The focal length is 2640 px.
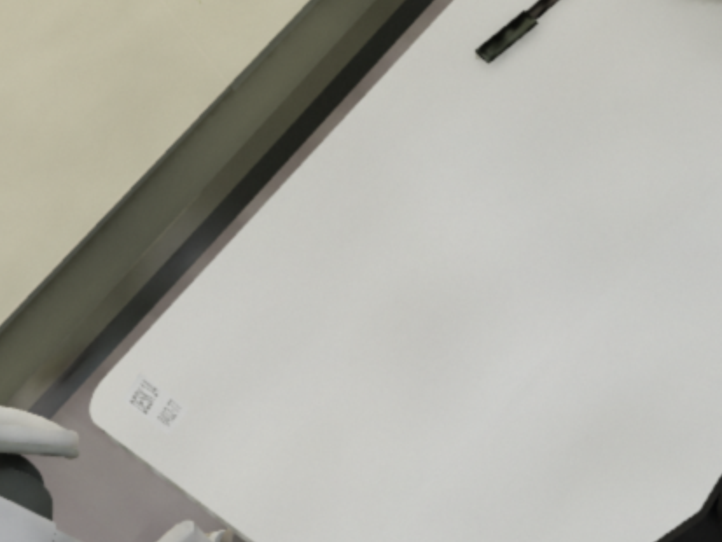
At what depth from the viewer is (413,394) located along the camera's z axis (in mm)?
1926

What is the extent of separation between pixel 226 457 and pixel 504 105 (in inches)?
14.06

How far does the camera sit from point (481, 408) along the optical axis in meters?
1.880

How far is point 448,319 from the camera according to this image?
195.9 cm

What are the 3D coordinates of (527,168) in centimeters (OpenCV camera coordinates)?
(12.6, -7.7, 202.2)

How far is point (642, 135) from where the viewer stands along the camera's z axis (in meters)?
1.978

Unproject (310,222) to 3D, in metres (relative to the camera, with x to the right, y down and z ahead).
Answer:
(-0.041, -0.038, 2.116)

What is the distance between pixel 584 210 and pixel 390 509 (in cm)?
27.4

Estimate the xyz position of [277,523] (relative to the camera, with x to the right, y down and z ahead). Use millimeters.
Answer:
(-61, 184, 1912)

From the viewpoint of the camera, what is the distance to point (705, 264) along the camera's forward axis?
185.8cm

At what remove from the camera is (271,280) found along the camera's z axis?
2.094 metres

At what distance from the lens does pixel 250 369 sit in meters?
2.038

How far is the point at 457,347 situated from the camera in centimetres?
193.4

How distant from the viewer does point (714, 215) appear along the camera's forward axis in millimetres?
1885
